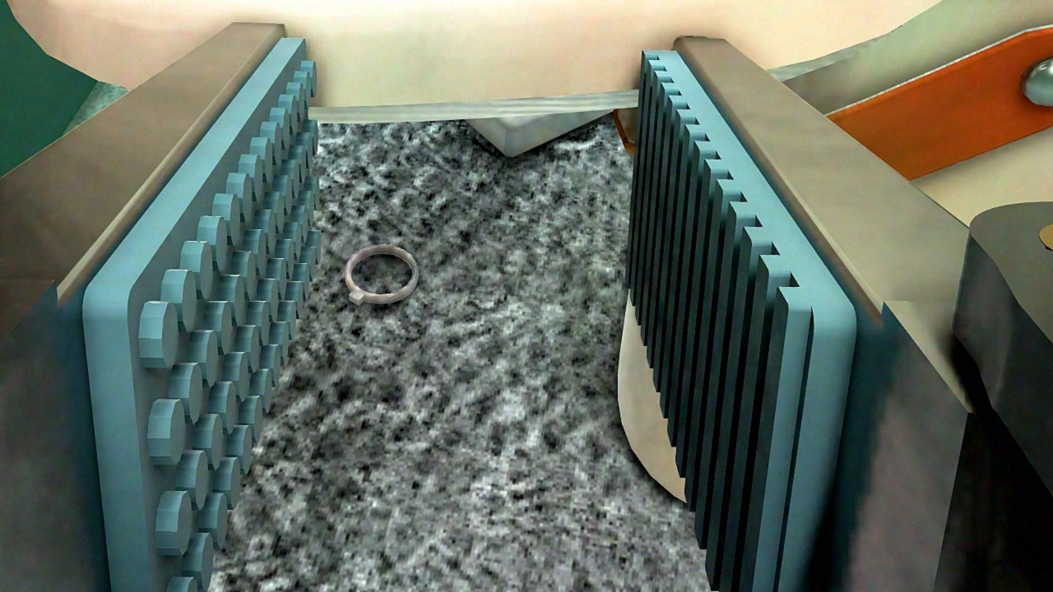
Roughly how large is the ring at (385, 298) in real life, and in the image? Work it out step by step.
True size ≈ 2.0 cm
Edges: (344, 277), (418, 270)
Apparent size = √((418 − 344)² + (277 − 270)²) = 74 px
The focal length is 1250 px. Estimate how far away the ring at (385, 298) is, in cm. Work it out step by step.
Distance from the camera = focal length × true size / apparent size = 1250 × 2.0 / 74 = 33.8 cm
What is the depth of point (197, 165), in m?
0.073
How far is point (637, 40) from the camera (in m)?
0.111
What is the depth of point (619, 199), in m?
0.366
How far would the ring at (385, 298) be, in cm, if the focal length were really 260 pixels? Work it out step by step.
Distance from the camera = focal length × true size / apparent size = 260 × 2.0 / 74 = 7.0 cm
